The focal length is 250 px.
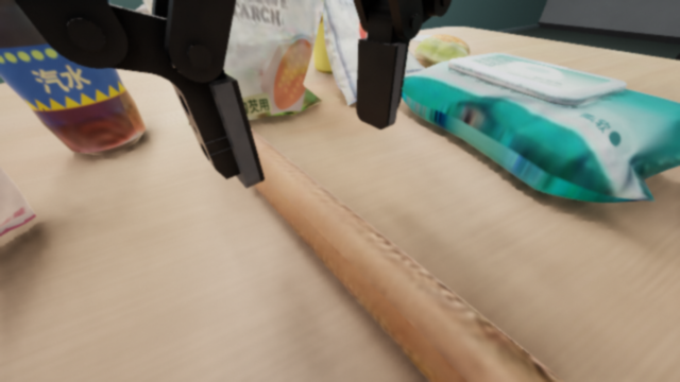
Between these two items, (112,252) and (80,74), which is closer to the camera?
(112,252)

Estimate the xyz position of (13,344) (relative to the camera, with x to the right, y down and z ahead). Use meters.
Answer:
(-0.135, 0.064, 0.103)

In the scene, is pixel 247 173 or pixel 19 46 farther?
pixel 19 46

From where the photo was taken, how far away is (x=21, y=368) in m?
0.097

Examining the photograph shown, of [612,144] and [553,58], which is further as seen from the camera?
[553,58]

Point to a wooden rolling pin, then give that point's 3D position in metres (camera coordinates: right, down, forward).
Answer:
[385, 281], at (0.016, 0.033, 0.091)

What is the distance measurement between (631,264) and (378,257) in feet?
0.432

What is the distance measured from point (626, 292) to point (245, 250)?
0.182 m

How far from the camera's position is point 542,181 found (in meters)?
0.148

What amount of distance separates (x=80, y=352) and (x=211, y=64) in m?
0.127

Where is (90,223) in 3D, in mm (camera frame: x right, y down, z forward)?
(-154, 20, 154)

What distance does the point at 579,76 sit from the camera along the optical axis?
17.0 centimetres

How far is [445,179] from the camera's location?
0.581ft

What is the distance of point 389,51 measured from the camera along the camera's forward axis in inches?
4.04

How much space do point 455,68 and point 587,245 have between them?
0.151m

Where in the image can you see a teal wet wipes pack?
(566,125)

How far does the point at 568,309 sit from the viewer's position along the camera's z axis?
4.24 inches

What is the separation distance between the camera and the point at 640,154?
129 mm

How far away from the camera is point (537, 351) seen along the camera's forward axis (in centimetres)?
9.6
